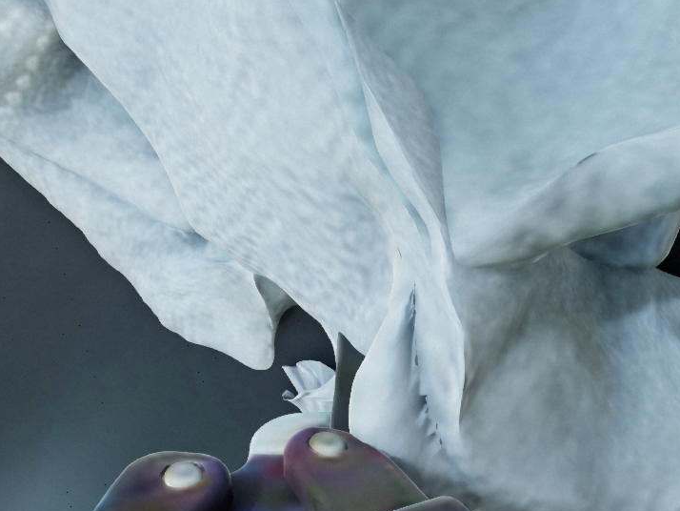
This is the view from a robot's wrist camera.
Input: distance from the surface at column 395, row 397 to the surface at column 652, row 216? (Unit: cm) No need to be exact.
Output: roughly 5 centimetres
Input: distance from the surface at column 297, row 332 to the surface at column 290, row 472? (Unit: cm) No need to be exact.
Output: roughly 10 centimetres
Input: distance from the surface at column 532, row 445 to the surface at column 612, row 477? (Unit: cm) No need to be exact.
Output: roughly 2 centimetres
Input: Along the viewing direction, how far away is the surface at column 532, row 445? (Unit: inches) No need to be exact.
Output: roughly 5 inches
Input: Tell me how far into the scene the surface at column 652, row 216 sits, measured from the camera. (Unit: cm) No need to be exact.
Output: roughly 13 centimetres
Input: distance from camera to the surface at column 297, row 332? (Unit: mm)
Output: roughly 214 millimetres
